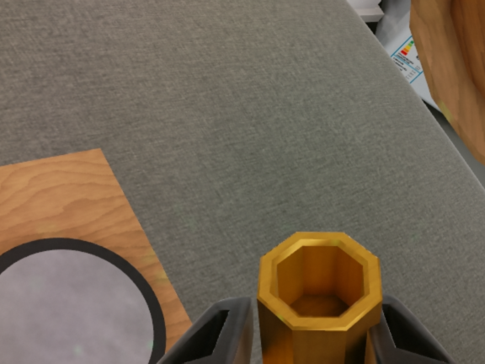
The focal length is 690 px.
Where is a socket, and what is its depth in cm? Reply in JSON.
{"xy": [332, 309], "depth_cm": 9.4}
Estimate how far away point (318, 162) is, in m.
0.511
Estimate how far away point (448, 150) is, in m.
0.649
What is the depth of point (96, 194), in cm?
28.7
